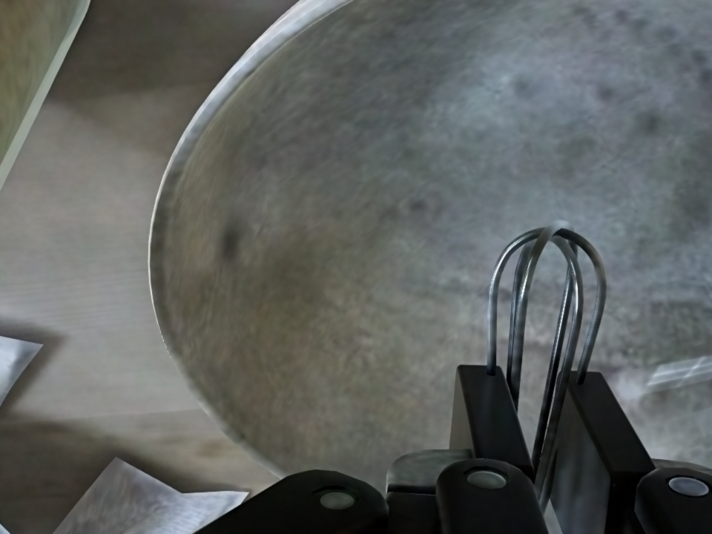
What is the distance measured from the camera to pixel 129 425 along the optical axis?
11.38 inches

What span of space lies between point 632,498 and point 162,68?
0.13 meters

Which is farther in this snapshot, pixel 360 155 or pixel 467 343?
pixel 467 343

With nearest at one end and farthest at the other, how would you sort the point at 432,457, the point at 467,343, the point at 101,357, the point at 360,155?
the point at 432,457 < the point at 360,155 < the point at 467,343 < the point at 101,357

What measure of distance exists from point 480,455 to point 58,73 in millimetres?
124

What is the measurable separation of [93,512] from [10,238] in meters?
0.08

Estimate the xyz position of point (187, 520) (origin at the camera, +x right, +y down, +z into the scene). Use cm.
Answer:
(-4.9, 7.4, 30.7)

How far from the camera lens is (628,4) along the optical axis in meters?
0.18

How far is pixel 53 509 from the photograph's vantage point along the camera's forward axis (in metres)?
0.32

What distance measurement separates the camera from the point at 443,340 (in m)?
0.23

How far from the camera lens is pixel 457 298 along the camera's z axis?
232 mm

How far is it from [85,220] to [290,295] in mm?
55

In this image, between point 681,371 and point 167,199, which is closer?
point 167,199

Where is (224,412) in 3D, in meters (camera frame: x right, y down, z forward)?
(-0.025, 0.028, 0.202)

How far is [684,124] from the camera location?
8.01 inches

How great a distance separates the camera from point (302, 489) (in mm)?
121

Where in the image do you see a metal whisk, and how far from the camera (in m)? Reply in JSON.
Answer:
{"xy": [532, 239], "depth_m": 0.155}

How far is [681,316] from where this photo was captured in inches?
8.86
